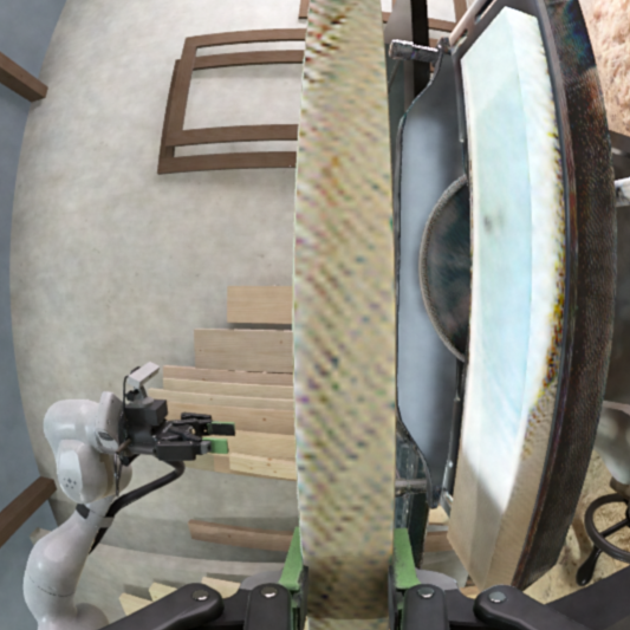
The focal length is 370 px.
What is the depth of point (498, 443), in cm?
24.5
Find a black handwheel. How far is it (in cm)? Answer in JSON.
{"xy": [584, 570], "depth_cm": 37.1}
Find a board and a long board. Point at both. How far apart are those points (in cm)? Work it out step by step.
Board: pixel (272, 300), depth ≈ 191.5 cm
Long board: pixel (341, 484), depth ≈ 9.9 cm
Gap in the image plane ≈ 46.4 cm
Depth gap = 191.5 − 9.9 = 181.6 cm
Total distance = √(gap in the image plane² + depth gap²) = √(46.4² + 181.6²) = 187.4 cm
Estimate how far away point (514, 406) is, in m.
0.226
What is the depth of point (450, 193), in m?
0.358
